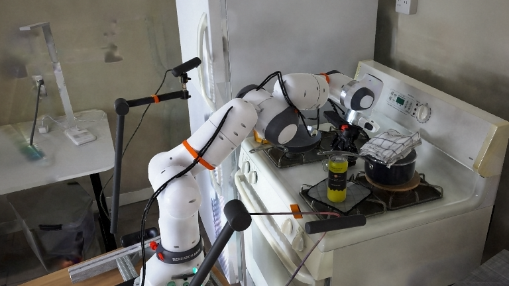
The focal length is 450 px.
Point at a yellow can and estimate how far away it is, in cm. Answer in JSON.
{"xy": [338, 190], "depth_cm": 139.6}
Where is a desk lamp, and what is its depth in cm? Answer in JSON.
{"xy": [83, 137], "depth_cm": 239.2}
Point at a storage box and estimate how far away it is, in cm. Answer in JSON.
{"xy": [56, 242], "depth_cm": 245.5}
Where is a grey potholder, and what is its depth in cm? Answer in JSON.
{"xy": [346, 206], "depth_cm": 140.1}
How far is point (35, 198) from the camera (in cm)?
265.4
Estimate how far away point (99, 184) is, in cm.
254.5
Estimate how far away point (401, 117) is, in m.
1.703
